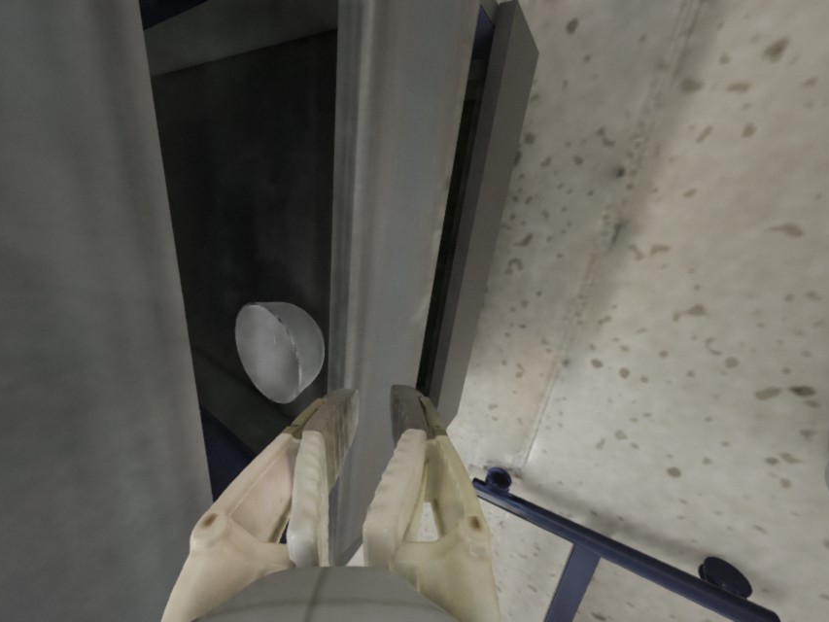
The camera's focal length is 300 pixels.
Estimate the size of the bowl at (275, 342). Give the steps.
Actual size ≈ 12.5 cm
Opposite edges: (279, 302), (279, 403)
Apparent size = 403 − 302 = 101 px
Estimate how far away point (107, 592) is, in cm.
13.3
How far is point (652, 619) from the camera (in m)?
0.64
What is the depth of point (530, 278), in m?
0.60
